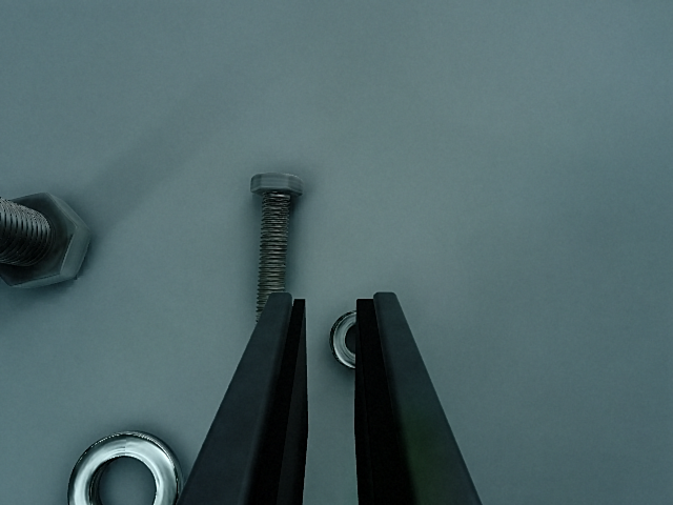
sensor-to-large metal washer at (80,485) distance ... 160 millimeters
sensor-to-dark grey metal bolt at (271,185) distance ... 164 millimeters
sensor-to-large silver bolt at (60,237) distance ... 166 millimeters
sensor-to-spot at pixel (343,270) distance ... 177 millimeters
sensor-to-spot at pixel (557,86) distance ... 187 millimeters
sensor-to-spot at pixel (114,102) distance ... 186 millimeters
